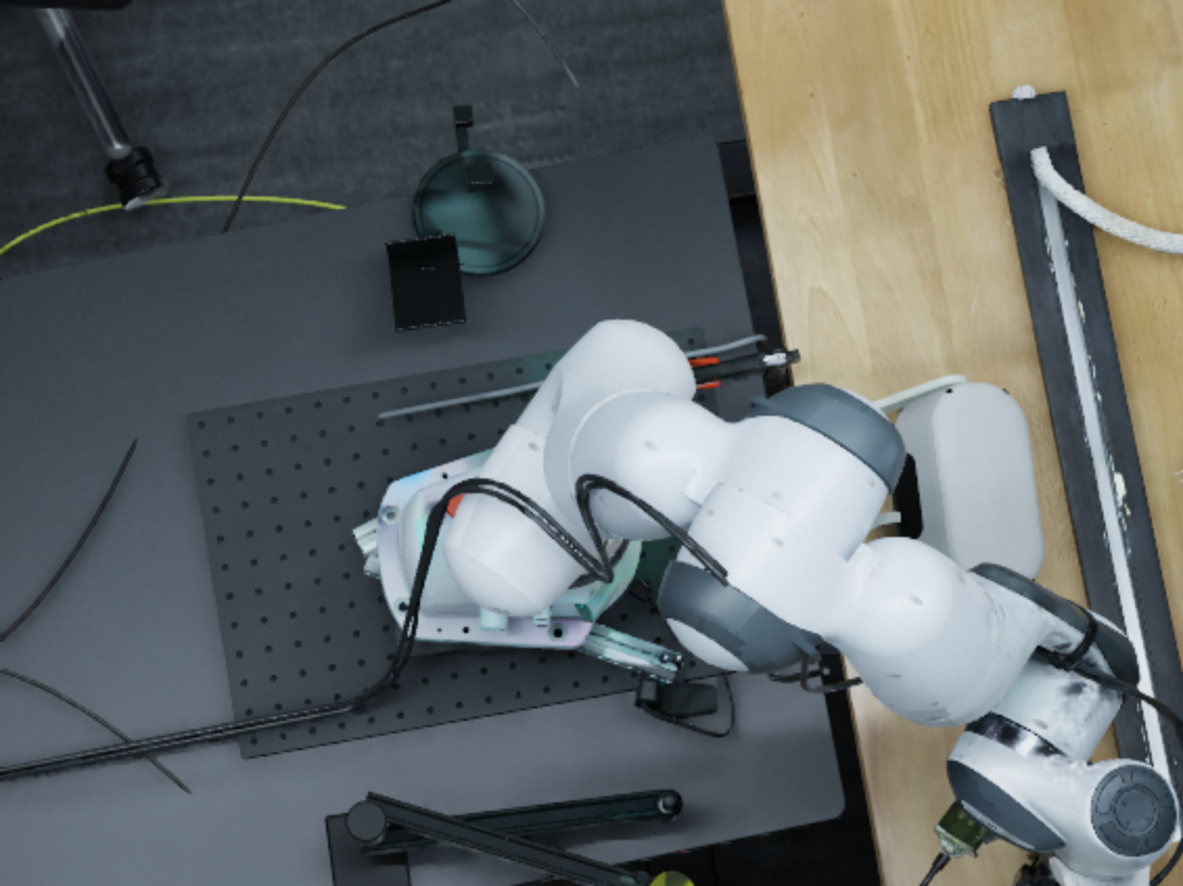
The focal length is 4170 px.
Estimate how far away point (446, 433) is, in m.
3.619
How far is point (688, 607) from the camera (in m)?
2.899
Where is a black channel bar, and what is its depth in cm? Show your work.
Location: (1096, 416)
Endpoints: (1060, 472), (1139, 456)
Apparent span = √((1139 - 1060)² + (472 - 456)²) = 81 px
Actual span ≈ 7.1 cm
Distance from the camera = focal length × actual span / apparent span = 4170 × 7.1 / 81 = 365.5 cm
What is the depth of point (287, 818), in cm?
355.2
